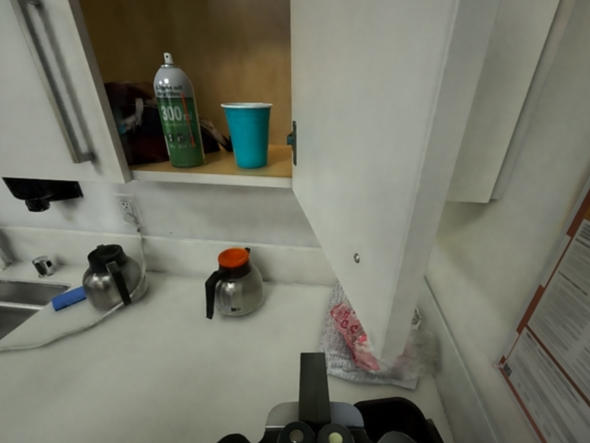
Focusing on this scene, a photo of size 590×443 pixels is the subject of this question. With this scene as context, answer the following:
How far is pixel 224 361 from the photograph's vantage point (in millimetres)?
700

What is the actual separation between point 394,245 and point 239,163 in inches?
16.91

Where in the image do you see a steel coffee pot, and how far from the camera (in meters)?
(99, 288), 0.820 meters

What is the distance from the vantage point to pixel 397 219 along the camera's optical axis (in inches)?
5.65

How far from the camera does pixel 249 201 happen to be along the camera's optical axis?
2.804ft

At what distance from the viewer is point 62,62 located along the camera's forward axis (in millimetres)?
427

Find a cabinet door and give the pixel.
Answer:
(395,22)

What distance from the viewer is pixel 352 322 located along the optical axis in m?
0.667

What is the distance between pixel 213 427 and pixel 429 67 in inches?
28.08

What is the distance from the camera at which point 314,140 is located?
29.9cm

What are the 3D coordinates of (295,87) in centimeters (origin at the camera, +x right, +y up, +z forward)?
(0.2, 19.3, 37.6)

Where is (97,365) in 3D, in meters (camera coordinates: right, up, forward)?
(-0.499, -0.366, 0.702)

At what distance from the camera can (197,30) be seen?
0.646m

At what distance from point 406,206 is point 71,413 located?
0.832 m

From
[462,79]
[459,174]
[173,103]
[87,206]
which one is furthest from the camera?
[87,206]

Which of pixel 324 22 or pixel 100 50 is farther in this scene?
pixel 100 50

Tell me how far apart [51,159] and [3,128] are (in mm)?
89

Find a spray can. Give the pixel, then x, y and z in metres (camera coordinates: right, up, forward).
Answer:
(165, 83), at (-0.218, 0.236, 0.460)

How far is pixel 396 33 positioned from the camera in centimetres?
12.8

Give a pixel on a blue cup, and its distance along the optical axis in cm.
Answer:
[242, 118], 47.1 cm

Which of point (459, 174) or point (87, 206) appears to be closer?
point (459, 174)
